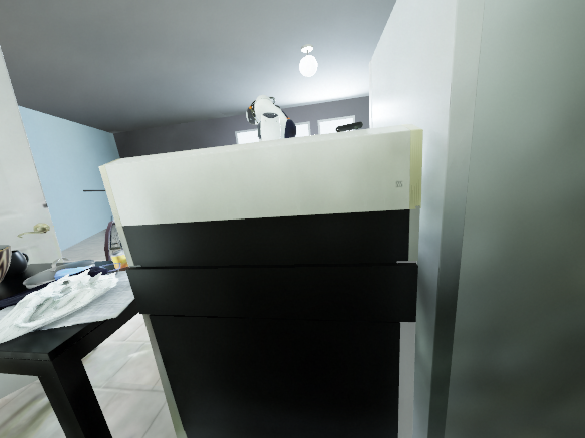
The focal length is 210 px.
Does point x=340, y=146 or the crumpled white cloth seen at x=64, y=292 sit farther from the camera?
The crumpled white cloth seen at x=64, y=292
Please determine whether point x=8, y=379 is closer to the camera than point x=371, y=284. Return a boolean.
False
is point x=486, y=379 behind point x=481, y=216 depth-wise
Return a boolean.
True
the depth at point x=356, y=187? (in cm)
44.7 cm
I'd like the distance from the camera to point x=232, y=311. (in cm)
57.7 cm
